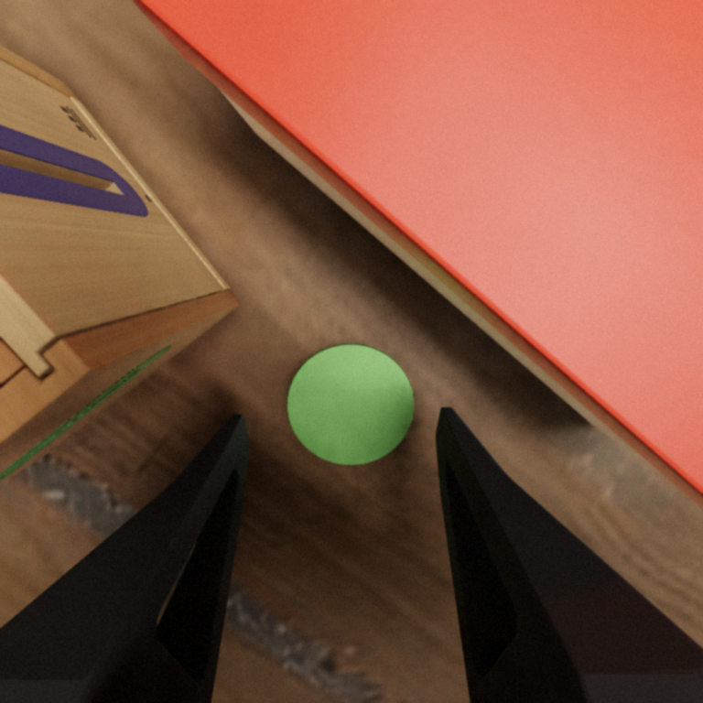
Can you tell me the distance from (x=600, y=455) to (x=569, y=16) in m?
0.143

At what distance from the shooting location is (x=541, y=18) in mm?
58

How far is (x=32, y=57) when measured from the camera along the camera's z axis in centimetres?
13.1

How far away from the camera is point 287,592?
0.561 ft

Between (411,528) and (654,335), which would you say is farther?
(411,528)

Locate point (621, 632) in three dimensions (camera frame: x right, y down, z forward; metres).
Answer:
(0.037, 0.039, 0.061)

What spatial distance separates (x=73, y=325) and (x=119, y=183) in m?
0.070

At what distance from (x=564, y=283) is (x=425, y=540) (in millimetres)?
129

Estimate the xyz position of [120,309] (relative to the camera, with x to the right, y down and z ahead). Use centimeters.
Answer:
(-4.1, -0.7, 7.9)

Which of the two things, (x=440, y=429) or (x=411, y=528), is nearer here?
(x=440, y=429)

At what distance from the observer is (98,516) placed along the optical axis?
164mm

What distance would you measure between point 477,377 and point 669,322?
3.42 inches

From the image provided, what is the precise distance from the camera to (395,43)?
58 mm

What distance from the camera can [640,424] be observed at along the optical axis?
0.070 metres

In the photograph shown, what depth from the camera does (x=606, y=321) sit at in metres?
0.066

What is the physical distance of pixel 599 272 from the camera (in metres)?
0.065

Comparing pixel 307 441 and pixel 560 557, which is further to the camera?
pixel 307 441
